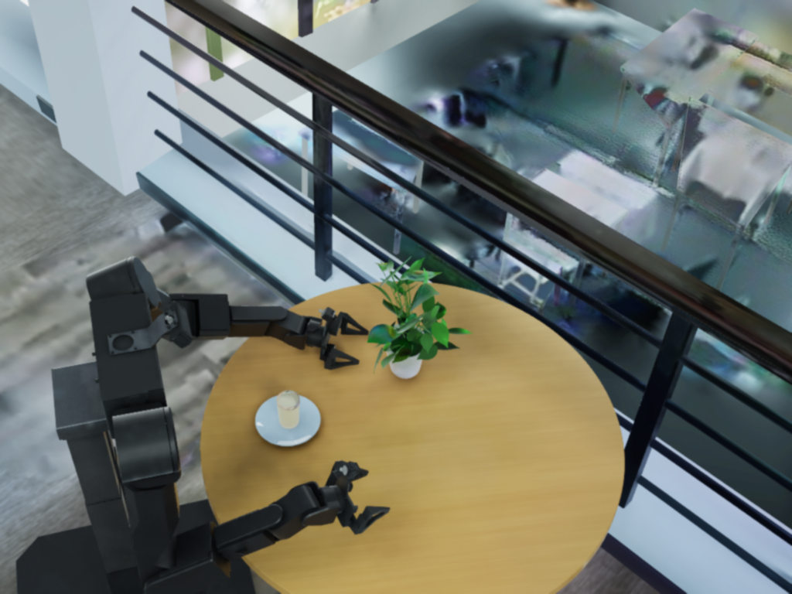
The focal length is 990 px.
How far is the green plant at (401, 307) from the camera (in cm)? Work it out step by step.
Real size ≈ 26.6 cm
Opposite edges: (379, 263), (427, 359)
Size in pixels = √((427 − 379)² + (359 − 263)²) = 107 px
Distance from the camera = focal length × real size ÷ size in pixels = 990 × 26.6 ÷ 107 = 246.1 cm
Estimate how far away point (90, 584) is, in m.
2.651
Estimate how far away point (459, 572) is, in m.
2.151
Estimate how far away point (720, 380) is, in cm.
253.7
